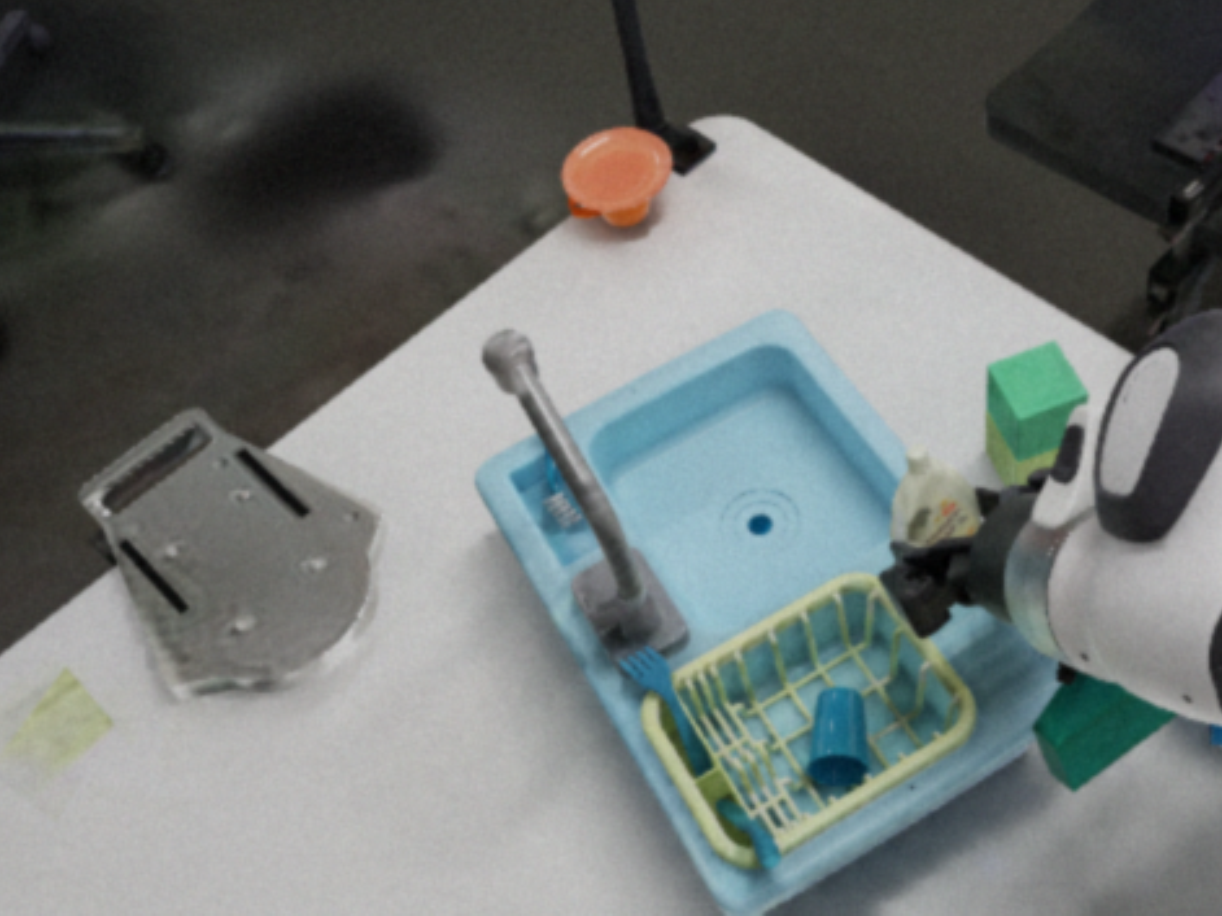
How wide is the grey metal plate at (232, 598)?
0.176 m.
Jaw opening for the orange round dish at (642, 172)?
0.097 m.
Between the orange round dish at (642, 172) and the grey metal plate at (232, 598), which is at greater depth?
The orange round dish.
